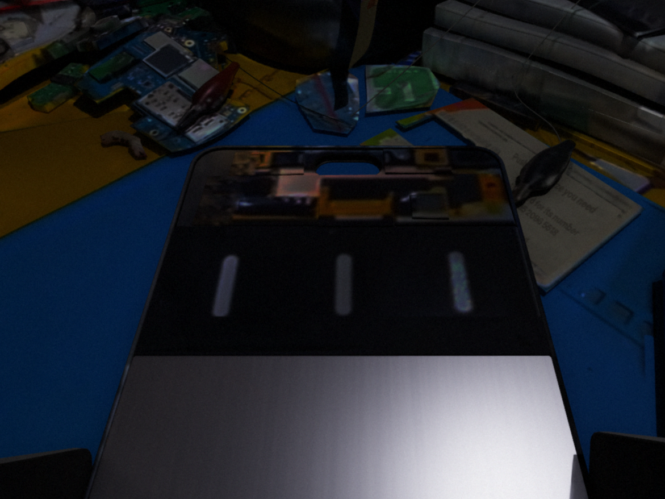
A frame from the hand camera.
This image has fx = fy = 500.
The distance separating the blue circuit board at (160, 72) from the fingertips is 0.183m.
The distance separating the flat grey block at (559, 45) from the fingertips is 0.166m.
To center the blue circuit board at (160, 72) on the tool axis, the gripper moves 0.078m left and 0.095m up.
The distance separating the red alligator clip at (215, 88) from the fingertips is 0.160m.
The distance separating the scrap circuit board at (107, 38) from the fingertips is 0.209m.
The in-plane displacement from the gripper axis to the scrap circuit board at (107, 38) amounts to 0.103m left and 0.111m up.
